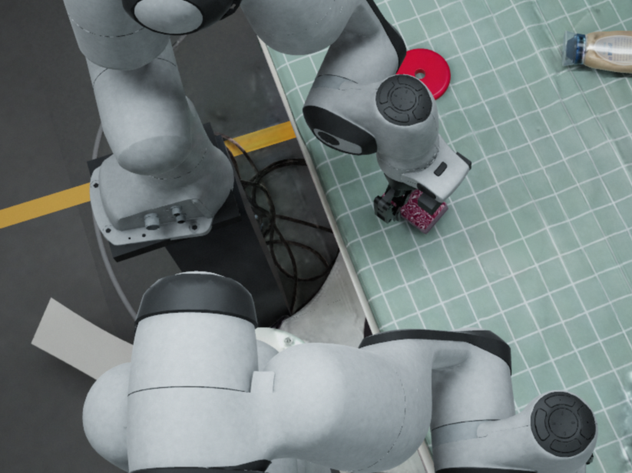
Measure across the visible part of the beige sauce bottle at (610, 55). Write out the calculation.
Actual span ≈ 6.3 cm
Edges: (610, 31), (610, 71)
Span in the image = 71 − 31 = 40 px
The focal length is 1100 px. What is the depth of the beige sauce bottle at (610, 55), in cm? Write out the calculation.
Depth = focal length × actual span ÷ span in the image = 1100 × 6.3 ÷ 40 = 173.2 cm
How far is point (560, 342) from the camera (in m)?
1.639
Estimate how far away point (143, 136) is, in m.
1.340
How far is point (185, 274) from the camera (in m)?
0.937
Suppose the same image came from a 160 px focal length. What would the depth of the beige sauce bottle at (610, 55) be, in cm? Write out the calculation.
Depth = focal length × actual span ÷ span in the image = 160 × 6.3 ÷ 40 = 25.2 cm
